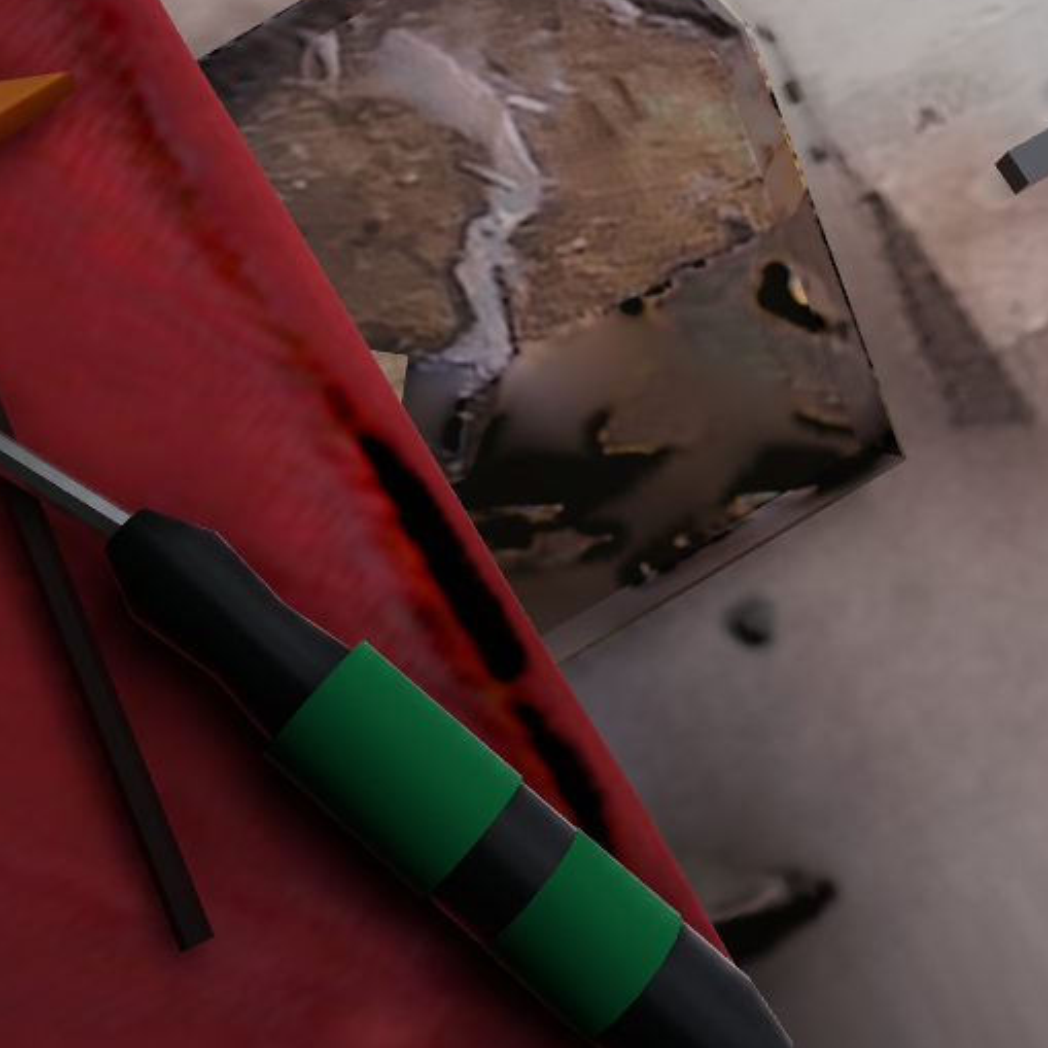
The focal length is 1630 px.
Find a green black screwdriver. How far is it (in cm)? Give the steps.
Location: (484, 884)
Edge pixels: (281, 771), (383, 656)
Span in pixels = √((383 - 281)² + (771 - 656)²) = 154 px
Actual span ≈ 2.4 cm
Depth = focal length · actual span / span in pixels = 1630 · 2.4 / 154 = 25.4 cm
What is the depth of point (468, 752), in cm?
25.7
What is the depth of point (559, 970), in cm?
25.0
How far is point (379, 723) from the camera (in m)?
0.252
